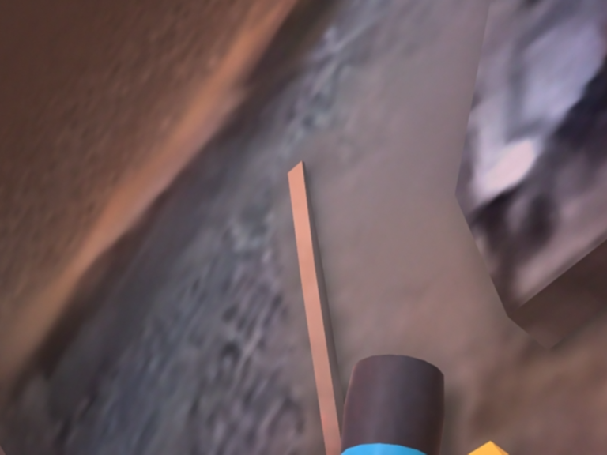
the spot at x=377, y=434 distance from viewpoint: 31.5 centimetres
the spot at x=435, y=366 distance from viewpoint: 32.6 centimetres
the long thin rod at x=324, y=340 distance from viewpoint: 37.1 centimetres
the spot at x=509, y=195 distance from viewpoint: 32.6 centimetres
